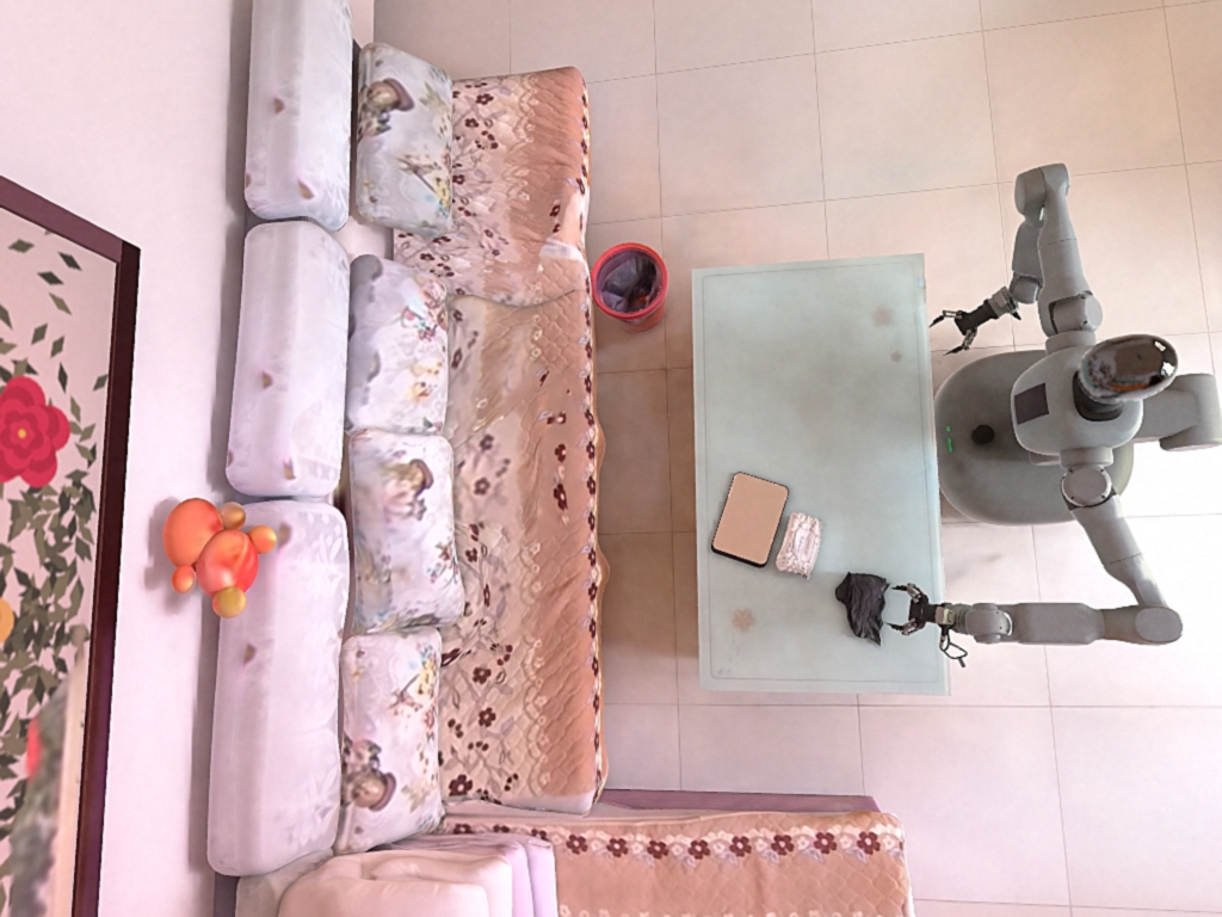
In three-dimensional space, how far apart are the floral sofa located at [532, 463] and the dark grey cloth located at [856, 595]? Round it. approx. 106 centimeters
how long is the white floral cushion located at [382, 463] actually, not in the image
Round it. approx. 59 centimeters
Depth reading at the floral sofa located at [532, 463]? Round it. approx. 254 centimeters
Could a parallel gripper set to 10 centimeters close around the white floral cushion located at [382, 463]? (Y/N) N
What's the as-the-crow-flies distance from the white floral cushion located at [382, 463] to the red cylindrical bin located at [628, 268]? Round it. approx. 107 centimeters
